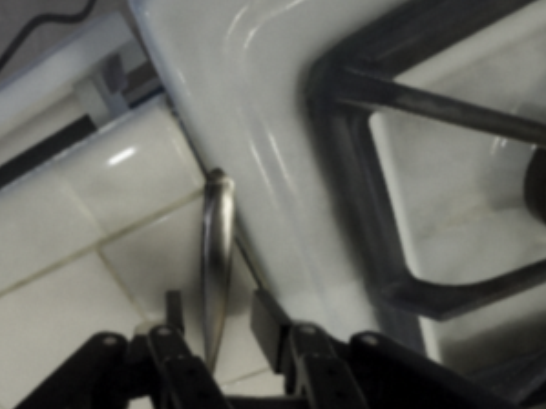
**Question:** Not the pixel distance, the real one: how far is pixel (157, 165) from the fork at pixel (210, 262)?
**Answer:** 50 millimetres.

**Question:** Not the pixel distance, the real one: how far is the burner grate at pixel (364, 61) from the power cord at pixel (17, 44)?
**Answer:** 374 millimetres.

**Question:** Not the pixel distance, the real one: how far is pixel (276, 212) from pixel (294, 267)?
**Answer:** 31 millimetres.

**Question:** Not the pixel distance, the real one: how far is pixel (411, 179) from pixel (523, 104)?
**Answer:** 55 millimetres.

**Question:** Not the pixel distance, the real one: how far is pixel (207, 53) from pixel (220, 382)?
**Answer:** 168 millimetres.

